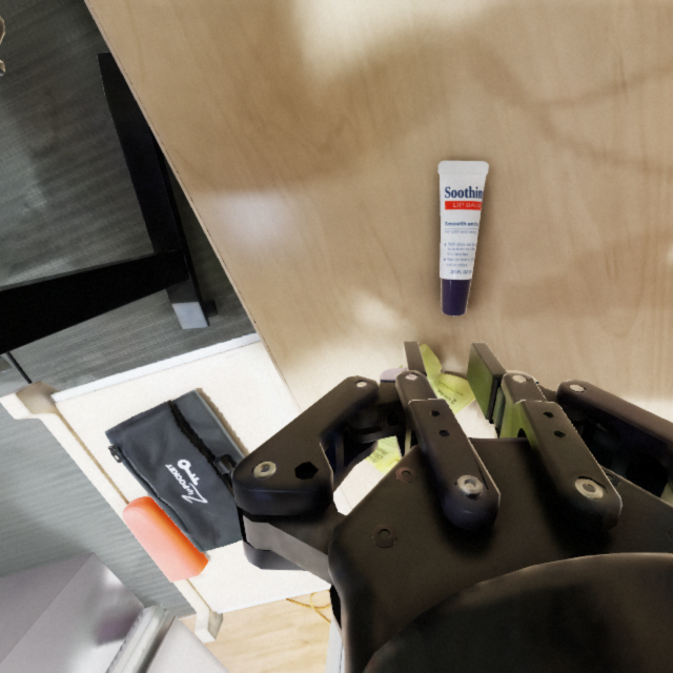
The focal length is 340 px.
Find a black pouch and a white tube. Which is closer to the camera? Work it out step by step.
Black pouch: at (199, 453), depth ≈ 32.8 cm
White tube: at (467, 186), depth ≈ 18.3 cm
Comparison: 18.3 < 32.8
Closer to the camera: white tube
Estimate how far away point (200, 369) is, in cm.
31.3
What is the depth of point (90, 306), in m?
0.585
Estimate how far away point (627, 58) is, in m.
0.168
